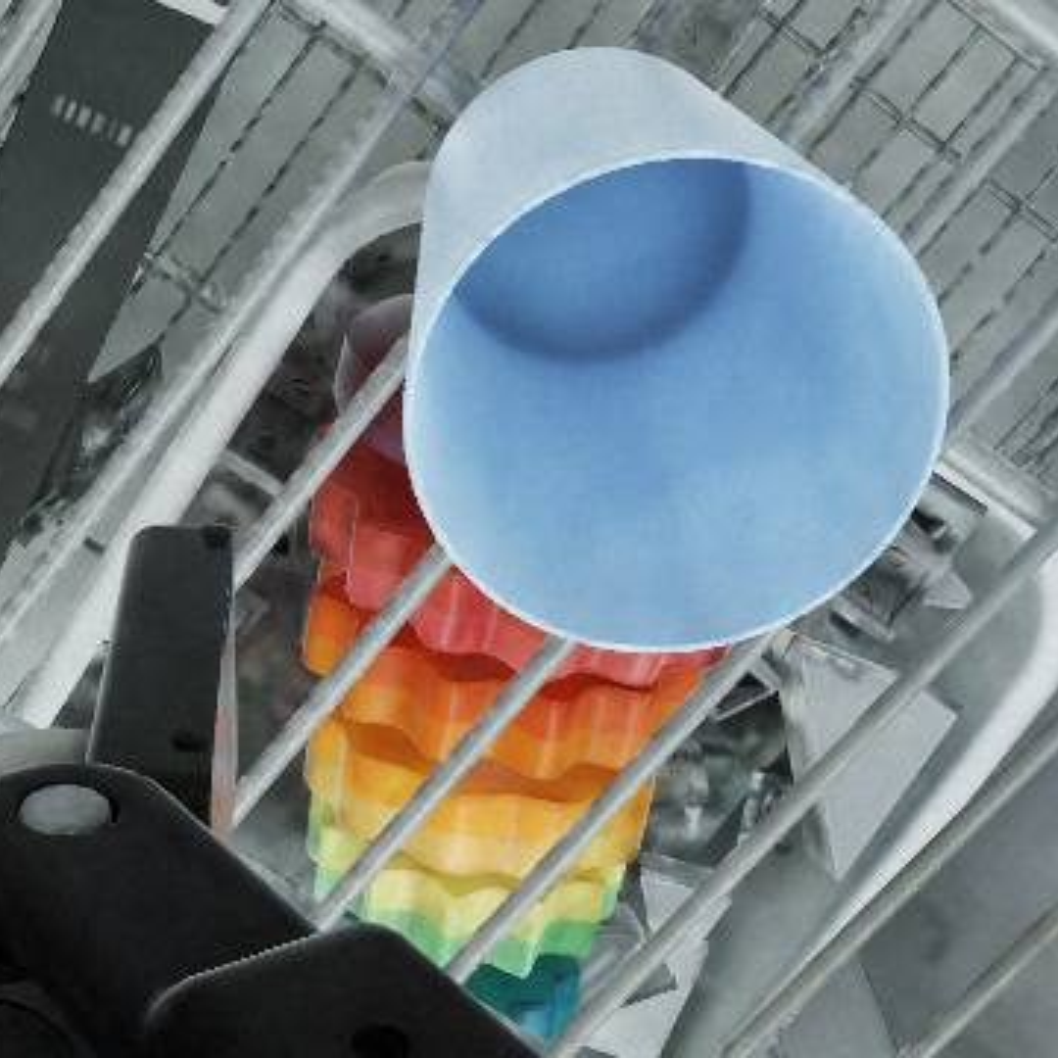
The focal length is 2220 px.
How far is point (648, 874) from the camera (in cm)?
86.0
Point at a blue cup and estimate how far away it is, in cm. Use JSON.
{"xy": [592, 439], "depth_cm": 24.7}
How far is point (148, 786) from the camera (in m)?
0.118
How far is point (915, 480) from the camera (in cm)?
20.3
